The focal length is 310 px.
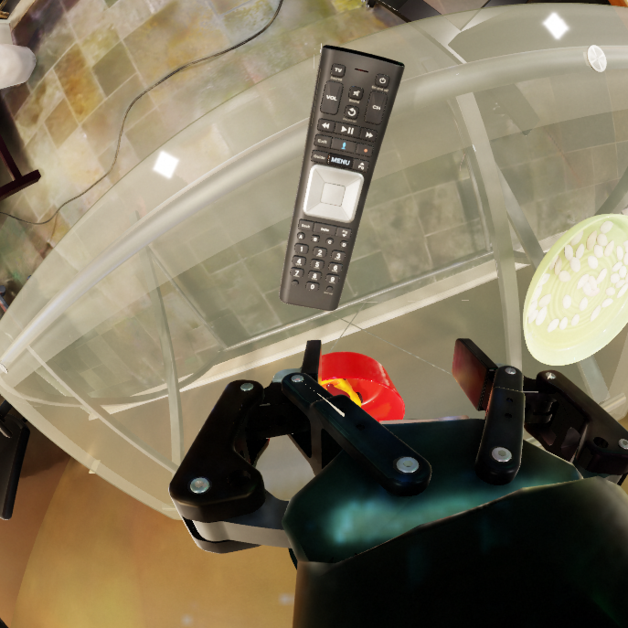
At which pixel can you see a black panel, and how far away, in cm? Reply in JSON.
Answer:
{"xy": [4, 445], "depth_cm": 88.7}

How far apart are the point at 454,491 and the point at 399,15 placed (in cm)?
95.1

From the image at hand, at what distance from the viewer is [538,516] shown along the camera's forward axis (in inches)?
1.04

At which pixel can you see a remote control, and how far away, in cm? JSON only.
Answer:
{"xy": [342, 86], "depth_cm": 14.8}

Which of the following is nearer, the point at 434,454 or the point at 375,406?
the point at 434,454

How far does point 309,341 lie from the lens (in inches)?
6.08

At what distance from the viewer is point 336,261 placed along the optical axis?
8.70 inches

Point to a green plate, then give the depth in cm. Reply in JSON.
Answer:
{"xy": [613, 320], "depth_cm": 25.7}

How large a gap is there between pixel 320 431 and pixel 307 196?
0.15 metres

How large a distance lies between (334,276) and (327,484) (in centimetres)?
17.2

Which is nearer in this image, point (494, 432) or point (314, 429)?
point (494, 432)

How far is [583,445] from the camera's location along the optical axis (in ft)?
0.21

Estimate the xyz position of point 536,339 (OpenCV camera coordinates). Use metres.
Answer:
(0.241, 0.028, 0.283)

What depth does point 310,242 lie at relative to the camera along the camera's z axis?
8.38 inches

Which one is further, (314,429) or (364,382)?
(364,382)

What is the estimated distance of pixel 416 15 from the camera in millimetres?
516

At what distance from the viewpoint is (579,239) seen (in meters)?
0.21

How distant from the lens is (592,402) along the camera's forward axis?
8.0 cm

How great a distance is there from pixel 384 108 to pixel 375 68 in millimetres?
26

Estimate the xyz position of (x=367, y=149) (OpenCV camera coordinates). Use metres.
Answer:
(0.032, -0.100, 0.171)
